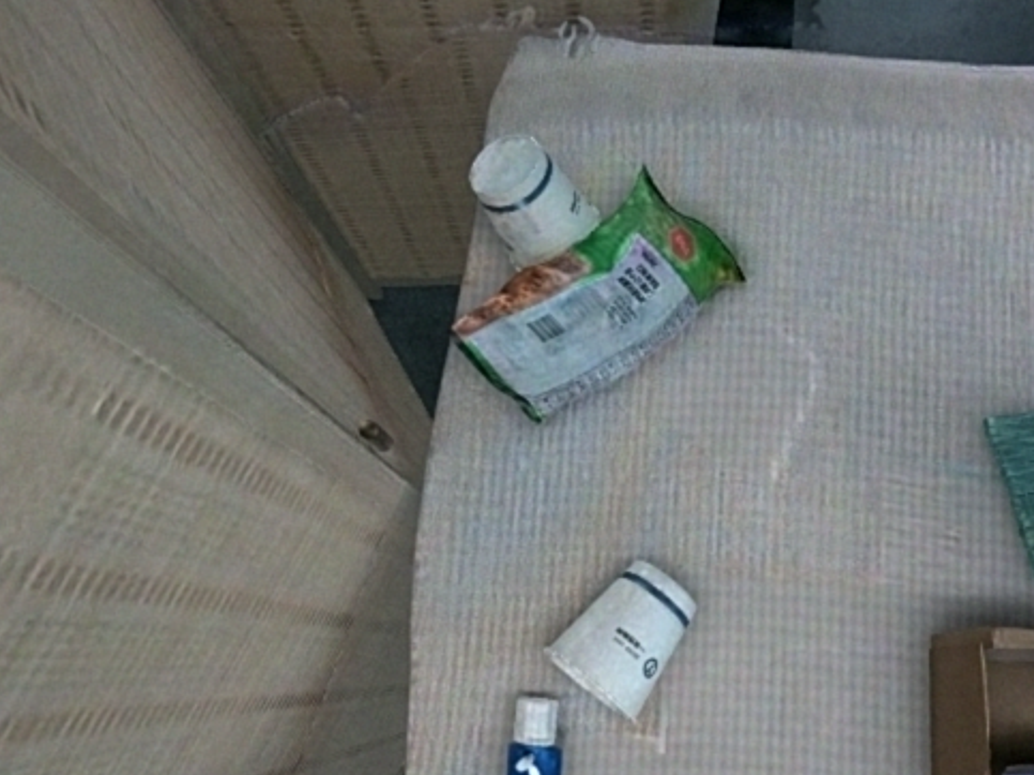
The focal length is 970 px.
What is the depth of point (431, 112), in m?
1.048
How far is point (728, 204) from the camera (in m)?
0.752
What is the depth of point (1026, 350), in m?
0.712
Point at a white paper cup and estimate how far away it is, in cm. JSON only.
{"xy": [613, 639], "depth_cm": 62.3}
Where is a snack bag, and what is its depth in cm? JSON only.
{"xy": [617, 313], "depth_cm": 68.8}
